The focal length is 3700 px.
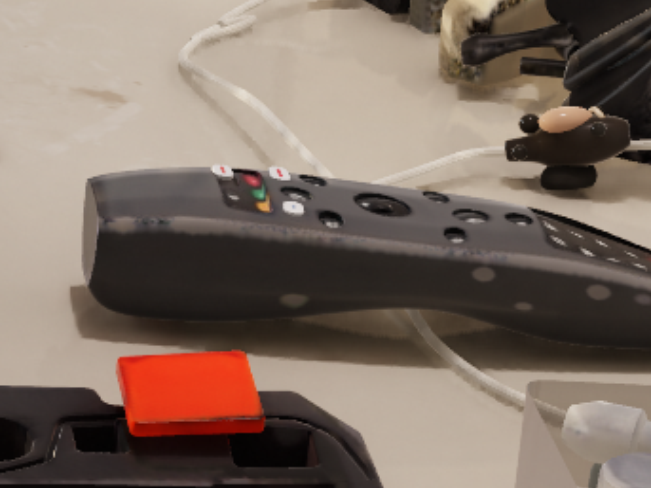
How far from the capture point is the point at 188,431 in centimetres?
93.1

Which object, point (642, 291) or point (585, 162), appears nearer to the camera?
point (642, 291)

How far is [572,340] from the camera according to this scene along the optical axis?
1100 mm

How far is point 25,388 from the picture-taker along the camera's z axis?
0.957m

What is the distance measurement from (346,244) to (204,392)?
0.130 metres

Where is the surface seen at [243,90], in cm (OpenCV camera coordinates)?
(-2.7, -5.1, 123.7)

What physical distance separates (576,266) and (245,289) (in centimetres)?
9.7

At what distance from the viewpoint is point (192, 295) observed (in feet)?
3.510

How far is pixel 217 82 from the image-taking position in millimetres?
1252

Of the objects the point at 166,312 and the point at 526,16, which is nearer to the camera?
the point at 166,312

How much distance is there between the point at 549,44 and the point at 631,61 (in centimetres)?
5.5

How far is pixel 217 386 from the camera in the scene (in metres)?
0.948

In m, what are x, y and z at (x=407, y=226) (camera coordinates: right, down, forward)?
(0.024, -0.005, 1.075)

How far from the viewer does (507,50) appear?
1.295m

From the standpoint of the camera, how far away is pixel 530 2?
1.308 meters

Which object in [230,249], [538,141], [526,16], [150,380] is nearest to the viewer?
[150,380]

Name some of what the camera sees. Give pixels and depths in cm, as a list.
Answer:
- grey remote control [467,249]: 107.2 cm
- white cable [223,25]: 132.9 cm

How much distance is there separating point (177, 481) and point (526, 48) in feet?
1.354
